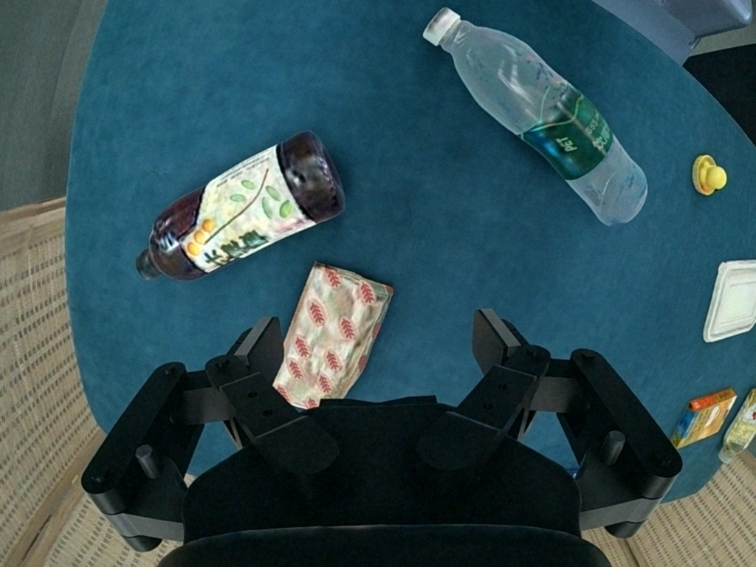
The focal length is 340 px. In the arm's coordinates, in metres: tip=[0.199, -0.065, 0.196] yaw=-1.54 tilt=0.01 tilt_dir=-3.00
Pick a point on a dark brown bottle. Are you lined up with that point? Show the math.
Dark brown bottle: pixel (209, 238)
Where the gripper would land: (375, 251)
Offset right in the picture ~ -0.118 m
Offset up in the picture ~ 0.032 m
Picture right, in the arm's axes = (cos(yaw), sin(yaw)) = (cos(-1.54), sin(-1.54)) = (0.031, -1.000)
Picture up, in the arm's axes = (-sin(yaw), cos(yaw)) = (1.000, 0.031)
Move = offset right * picture right + offset up * picture up = -0.118 * (0.031, -1.000) + 0.032 * (1.000, 0.031) = (0.028, 0.119) m
Goal = tip + move = (0.199, -0.065) + (0.028, 0.119) = (0.227, 0.054) m
Length of the move = sqrt(0.028**2 + 0.119**2) = 0.122 m
Lined up (within 0.02 m)? 0.122 >= 0.02, so no
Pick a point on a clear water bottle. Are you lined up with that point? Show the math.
Clear water bottle: pixel (567, 113)
Where the gripper would land: (375, 251)
Offset right in the picture ~ 0.140 m
Offset up in the picture ~ 0.116 m
Picture right, in the arm's axes = (cos(yaw), sin(yaw)) = (cos(-1.54), sin(-1.54)) = (0.031, -1.000)
Picture up, in the arm's axes = (-sin(yaw), cos(yaw)) = (1.000, 0.031)
Move = offset right * picture right + offset up * picture up = 0.140 * (0.031, -1.000) + 0.116 * (1.000, 0.031) = (0.120, -0.136) m
Goal = tip + move = (0.199, -0.065) + (0.120, -0.136) = (0.319, -0.201) m
Length of the move = sqrt(0.120**2 + (-0.136)**2) = 0.181 m
Lined up (within 0.02 m)? 0.181 >= 0.02, so no
